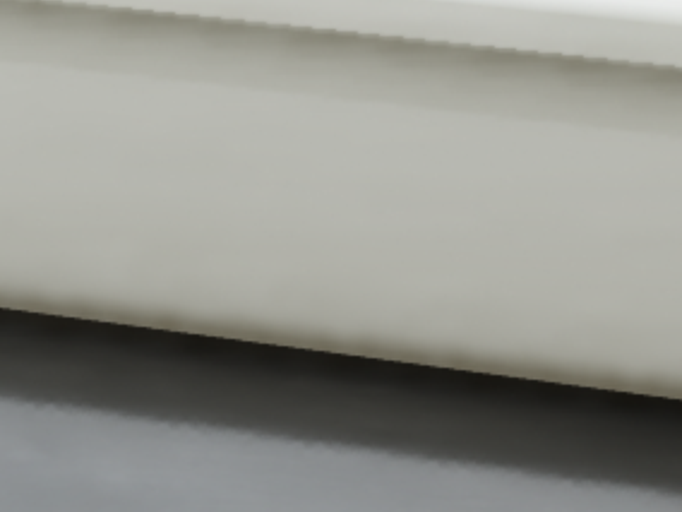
Q: Checking: how far is the spot at pixel (517, 376) from my camera right now, in millimetres? Answer in JSON.
A: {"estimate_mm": 319}
Q: distance from camera to the spot at pixel (627, 167), in millimetres? Answer in JSON.
A: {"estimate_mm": 293}
Q: How far is the spot at pixel (455, 73) away from the spot at pixel (627, 167), in millimetres? Answer in JSON.
A: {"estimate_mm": 32}
